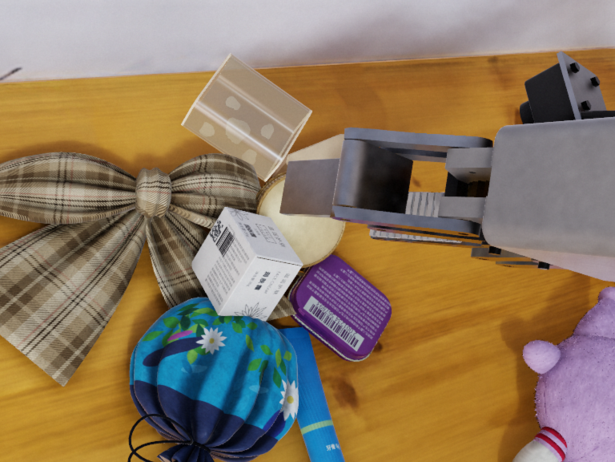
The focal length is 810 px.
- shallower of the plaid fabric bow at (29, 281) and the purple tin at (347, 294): plaid fabric bow
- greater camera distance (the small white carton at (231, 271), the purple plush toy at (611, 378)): purple plush toy
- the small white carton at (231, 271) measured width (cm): 4.9
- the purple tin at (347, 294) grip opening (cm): 5.6
